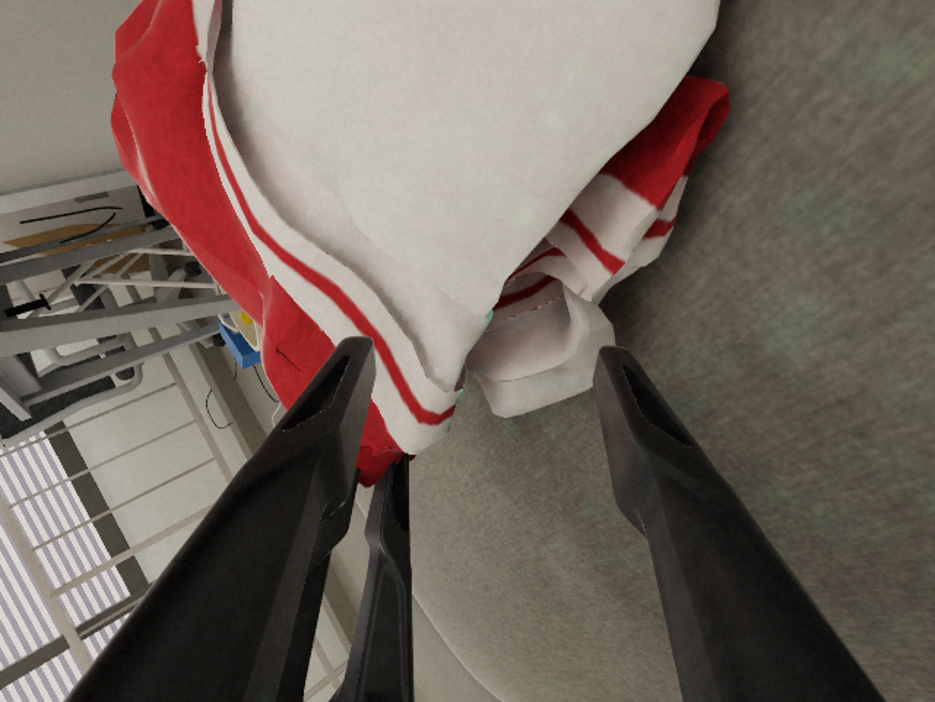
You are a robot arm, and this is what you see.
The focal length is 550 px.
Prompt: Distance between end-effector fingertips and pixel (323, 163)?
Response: 62 mm

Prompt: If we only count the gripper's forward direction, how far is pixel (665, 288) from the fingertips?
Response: 45 mm

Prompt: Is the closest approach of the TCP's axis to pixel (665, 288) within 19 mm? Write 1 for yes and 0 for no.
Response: 0

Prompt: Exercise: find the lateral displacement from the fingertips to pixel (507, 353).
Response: Right 5 mm

